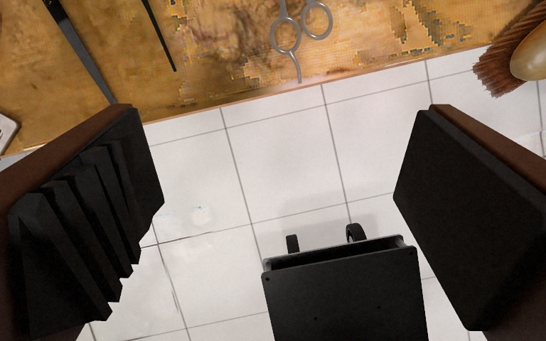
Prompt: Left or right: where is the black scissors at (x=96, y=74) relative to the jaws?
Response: Hmm, left.

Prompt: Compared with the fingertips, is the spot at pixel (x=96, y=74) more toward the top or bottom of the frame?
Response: The spot at pixel (x=96, y=74) is nearer the top of the frame than the fingertips.

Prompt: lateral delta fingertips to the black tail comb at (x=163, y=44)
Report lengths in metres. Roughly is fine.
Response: Estimate: 0.08 metres left.

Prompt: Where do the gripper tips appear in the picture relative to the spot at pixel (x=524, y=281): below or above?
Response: The gripper tips appear above the spot at pixel (x=524, y=281) in the picture.

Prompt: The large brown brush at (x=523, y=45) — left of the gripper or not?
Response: no

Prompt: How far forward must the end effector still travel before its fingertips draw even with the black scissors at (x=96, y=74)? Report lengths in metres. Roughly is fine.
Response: 0.15 metres forward.

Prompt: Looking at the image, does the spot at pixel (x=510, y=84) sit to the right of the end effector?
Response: yes

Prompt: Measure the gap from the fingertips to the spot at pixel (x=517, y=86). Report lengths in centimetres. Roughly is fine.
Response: Something like 22 centimetres.

